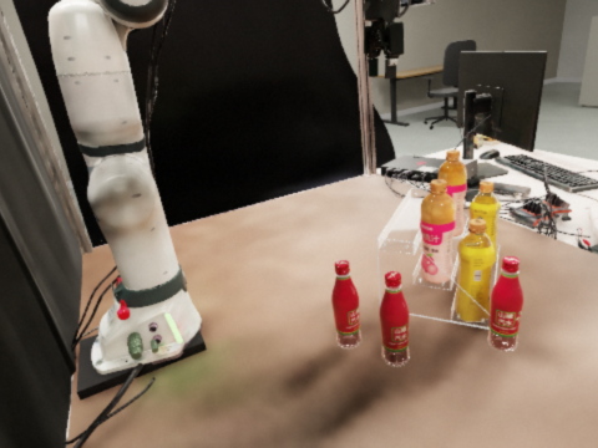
Prompt: The yellow drink bottle @ (481, 258) is how far from the camera? Report lengths in mm.
Response: 734

Prompt: Work out how far the red bottle @ (400, 315) is from the camera's viewpoint. Report lengths in mm.
Response: 676

Prompt: What's the spatial distance between the spot at pixel (300, 182) and the spot at pixel (214, 391)? Report lengths in mm.
Response: 1112

Prompt: Does the screen @ (508, 123) lie beyond 700 mm of the camera? Answer yes or no.
Response: yes

Prompt: How far apart, point to point, are the red bottle @ (400, 315) and the yellow drink bottle @ (481, 258)? Report lengths in mm.
Response: 200

Prompt: The spot at pixel (460, 224) closer than the spot at pixel (214, 391)? Answer yes or no.
Response: no

